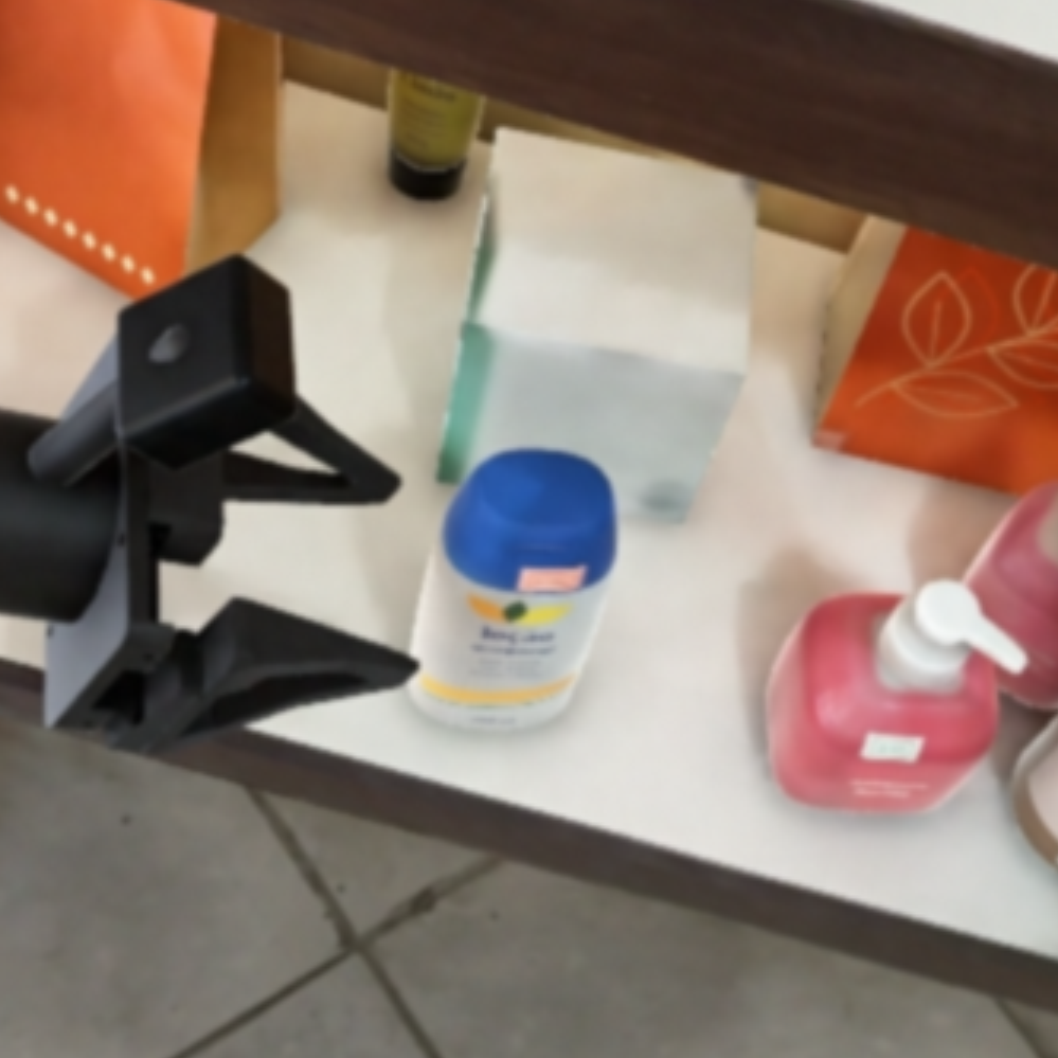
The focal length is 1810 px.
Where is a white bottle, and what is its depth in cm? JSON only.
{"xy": [538, 519], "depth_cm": 52.9}
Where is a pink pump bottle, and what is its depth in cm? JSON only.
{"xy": [868, 662], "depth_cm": 60.1}
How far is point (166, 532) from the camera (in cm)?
49.8
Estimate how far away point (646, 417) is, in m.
0.641
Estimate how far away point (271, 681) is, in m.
0.542
